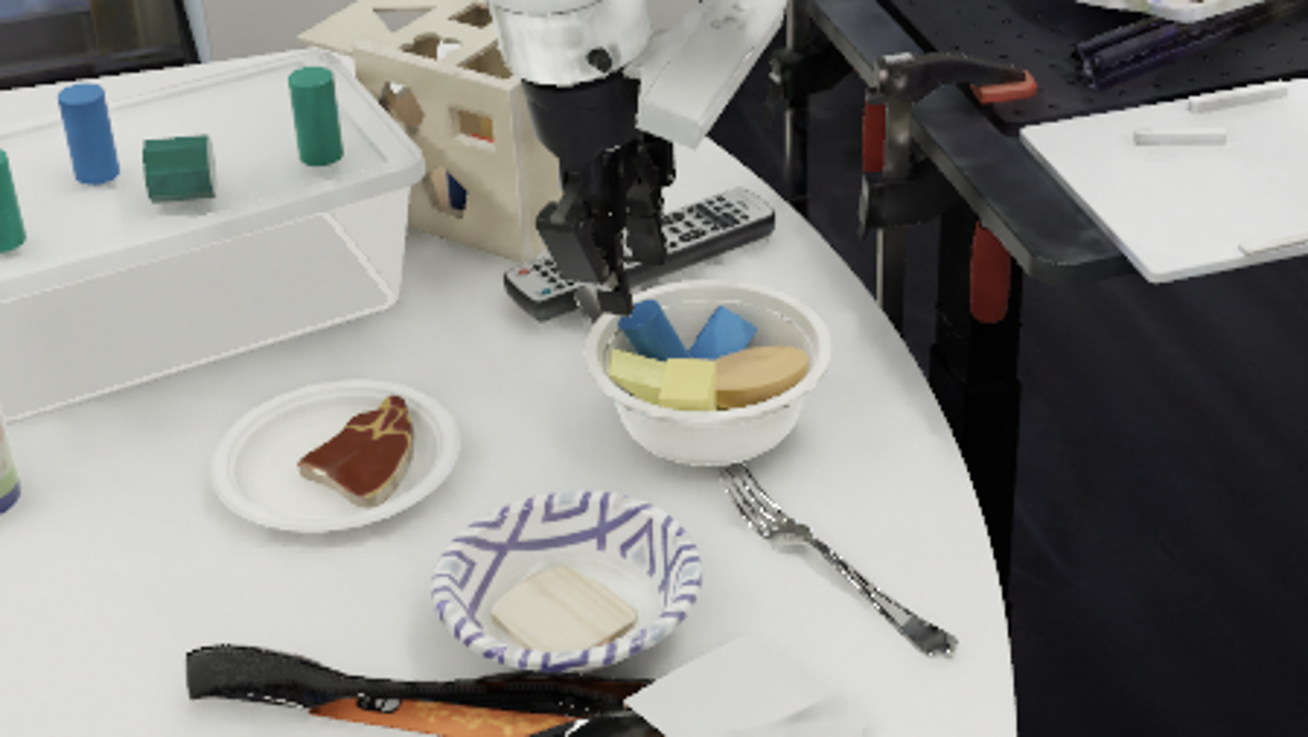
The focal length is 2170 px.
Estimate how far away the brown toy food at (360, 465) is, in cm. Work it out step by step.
Physical span ~ 6.6 cm
Endpoints: (330, 489), (413, 425)
Span in pixels = sqrt((413 - 330)**2 + (489 - 425)**2) = 105 px
Depth = focal length * physical span / span in pixels = 2170 * 6.6 / 105 = 136.4 cm
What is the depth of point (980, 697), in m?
1.18
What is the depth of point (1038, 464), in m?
2.57
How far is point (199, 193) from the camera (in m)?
1.39
